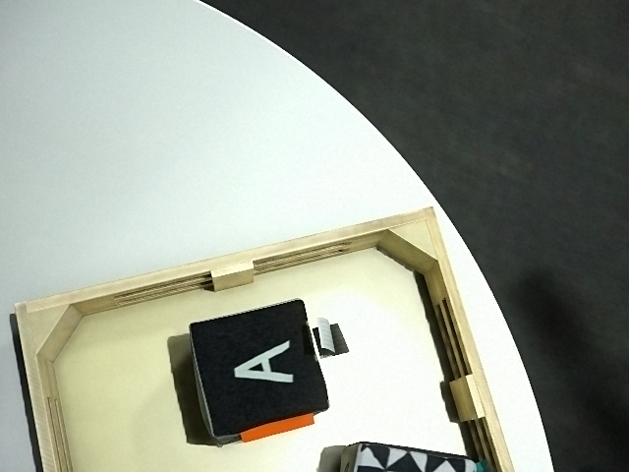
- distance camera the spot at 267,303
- 24.7 inches
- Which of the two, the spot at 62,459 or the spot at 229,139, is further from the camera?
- the spot at 229,139
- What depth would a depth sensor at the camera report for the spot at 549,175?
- 58.1 inches
